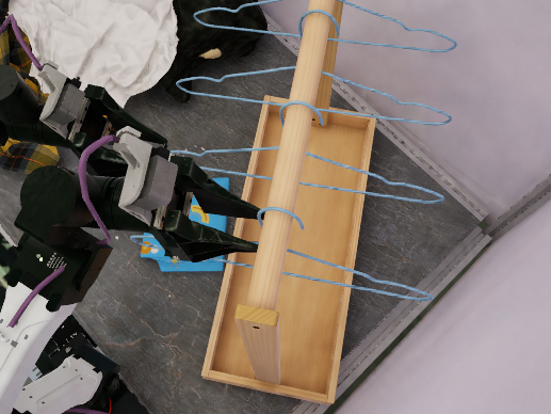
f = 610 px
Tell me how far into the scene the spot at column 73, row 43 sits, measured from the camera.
Maybe 3.9 feet.
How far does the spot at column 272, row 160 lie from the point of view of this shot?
The depth is 4.1 feet.
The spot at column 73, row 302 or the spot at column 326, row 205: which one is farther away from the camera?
The spot at column 326, row 205 is the more distant one.
